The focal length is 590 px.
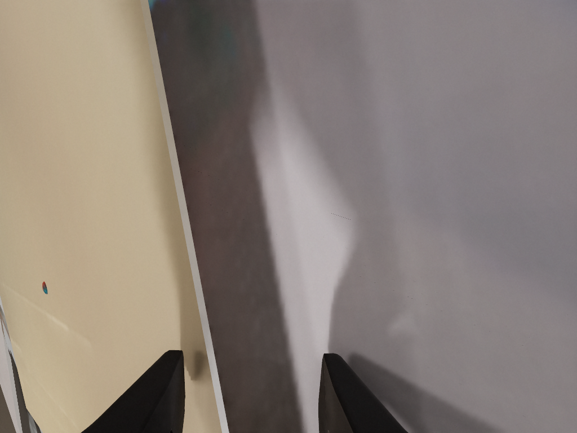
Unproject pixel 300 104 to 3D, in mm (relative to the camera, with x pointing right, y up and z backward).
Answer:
(2, 21, -112)

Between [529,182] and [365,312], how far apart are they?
1.73 inches

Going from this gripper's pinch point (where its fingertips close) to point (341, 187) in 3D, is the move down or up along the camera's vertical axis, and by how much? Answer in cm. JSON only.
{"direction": "up", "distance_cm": 3.6}

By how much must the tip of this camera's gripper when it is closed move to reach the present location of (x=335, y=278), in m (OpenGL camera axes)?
(0.016, 0.019, 0.000)

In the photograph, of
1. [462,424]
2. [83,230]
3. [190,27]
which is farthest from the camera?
[83,230]

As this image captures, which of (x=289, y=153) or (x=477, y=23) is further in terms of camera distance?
(x=289, y=153)

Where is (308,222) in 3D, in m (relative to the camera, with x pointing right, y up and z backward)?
(0.004, -0.001, -0.119)

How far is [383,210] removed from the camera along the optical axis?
0.100 meters

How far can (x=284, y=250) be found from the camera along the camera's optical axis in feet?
0.422

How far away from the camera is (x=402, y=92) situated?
90 millimetres

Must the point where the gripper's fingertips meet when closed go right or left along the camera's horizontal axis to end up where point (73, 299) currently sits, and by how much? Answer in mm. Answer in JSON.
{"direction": "left", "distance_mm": 63}

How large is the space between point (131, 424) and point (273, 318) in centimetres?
6.3

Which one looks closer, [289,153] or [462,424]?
[462,424]

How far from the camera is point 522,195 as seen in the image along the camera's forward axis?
0.077 m

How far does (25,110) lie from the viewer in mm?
193

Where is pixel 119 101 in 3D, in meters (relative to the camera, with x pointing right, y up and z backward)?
(-0.034, 0.023, -0.120)

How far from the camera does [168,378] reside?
0.096m

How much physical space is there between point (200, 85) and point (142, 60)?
0.126ft

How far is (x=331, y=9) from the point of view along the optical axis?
100 mm

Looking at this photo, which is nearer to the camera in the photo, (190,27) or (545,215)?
(545,215)

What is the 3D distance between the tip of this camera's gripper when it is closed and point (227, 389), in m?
0.060

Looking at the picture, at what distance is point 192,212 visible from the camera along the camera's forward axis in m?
0.165

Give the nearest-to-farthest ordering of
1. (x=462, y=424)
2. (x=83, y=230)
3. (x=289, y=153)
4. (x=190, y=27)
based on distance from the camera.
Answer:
1. (x=462, y=424)
2. (x=289, y=153)
3. (x=190, y=27)
4. (x=83, y=230)

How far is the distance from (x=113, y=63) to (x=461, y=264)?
78 mm

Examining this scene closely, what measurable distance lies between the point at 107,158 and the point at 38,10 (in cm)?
5.2

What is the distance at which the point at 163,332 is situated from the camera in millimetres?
127
